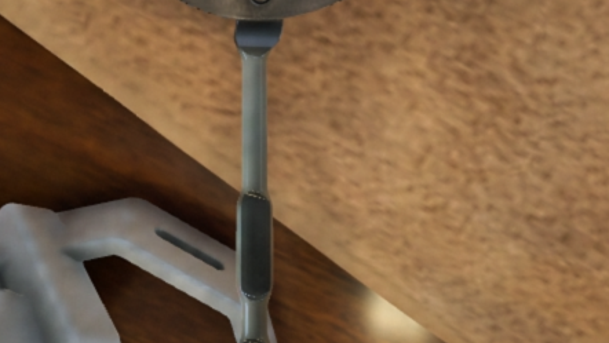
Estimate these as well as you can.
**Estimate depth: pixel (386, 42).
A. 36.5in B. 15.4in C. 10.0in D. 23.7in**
C

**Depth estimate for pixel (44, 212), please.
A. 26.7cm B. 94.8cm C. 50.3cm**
A

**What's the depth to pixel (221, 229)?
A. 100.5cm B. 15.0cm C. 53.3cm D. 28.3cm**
D

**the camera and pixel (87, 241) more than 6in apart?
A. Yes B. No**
A

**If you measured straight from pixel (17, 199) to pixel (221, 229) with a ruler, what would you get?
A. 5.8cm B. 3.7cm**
A

